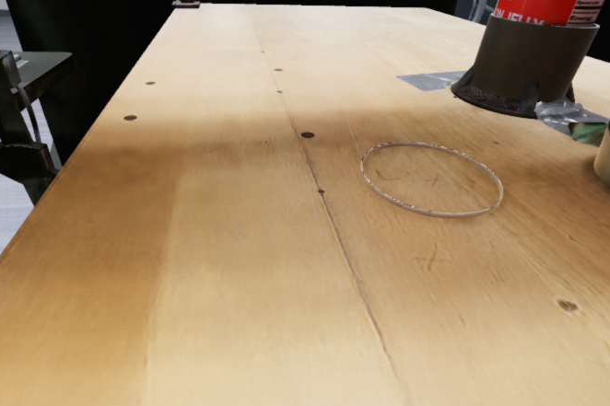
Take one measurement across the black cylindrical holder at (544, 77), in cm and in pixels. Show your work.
Physical span ≈ 7.3 cm
Edges: (501, 114), (511, 20)
Span in pixels = sqrt((511 - 501)^2 + (114 - 20)^2) = 95 px
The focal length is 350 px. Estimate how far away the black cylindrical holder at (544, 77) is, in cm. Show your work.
Depth = focal length * physical span / span in pixels = 350 * 7.3 / 95 = 26.9 cm
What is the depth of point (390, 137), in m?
0.246
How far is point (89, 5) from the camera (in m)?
0.760
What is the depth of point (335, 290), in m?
0.134
